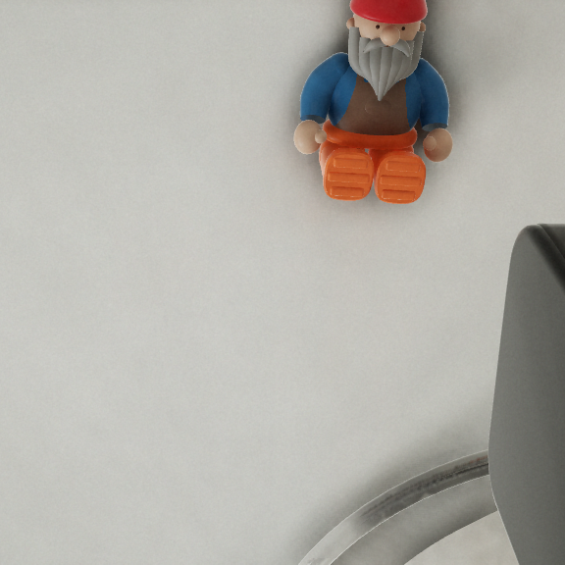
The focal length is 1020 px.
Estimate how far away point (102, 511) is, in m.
0.21
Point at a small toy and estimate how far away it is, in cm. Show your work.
Location: (381, 77)
Endpoints: (300, 102), (449, 102)
Apparent size = 449 - 300 = 149 px
True size ≈ 2.4 cm
Depth = focal length × true size / apparent size = 1020 × 2.4 / 149 = 16.4 cm
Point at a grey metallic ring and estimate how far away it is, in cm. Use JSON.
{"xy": [419, 489], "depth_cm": 19.2}
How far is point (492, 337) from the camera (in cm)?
19.0
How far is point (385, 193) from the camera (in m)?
0.16
